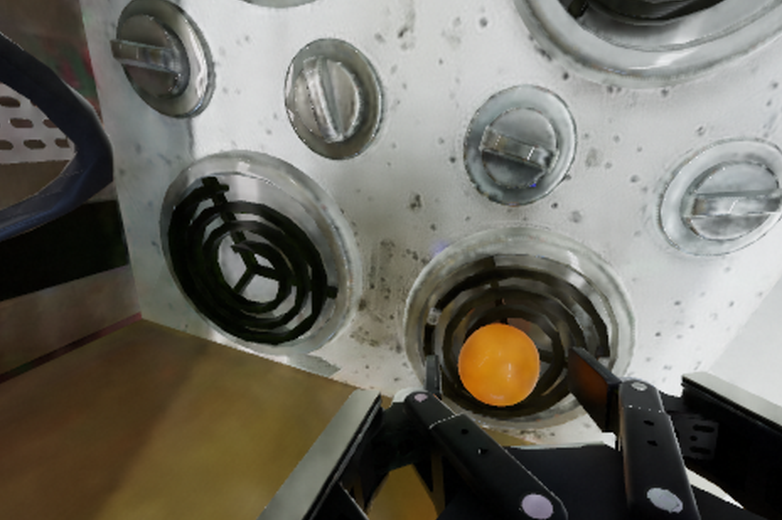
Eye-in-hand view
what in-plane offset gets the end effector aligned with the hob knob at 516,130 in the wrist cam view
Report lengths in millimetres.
right: 3 millimetres, up: 111 millimetres

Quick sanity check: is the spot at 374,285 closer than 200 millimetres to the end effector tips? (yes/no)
yes

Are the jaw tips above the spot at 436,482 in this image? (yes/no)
yes

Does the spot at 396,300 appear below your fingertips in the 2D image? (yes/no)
no

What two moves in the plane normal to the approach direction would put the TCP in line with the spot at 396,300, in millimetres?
left: 58 millimetres, up: 22 millimetres

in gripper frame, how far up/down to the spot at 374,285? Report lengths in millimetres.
up: 32 millimetres

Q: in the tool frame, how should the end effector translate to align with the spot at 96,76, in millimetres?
left: 226 millimetres, up: 151 millimetres

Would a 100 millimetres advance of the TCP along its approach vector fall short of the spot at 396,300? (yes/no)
no

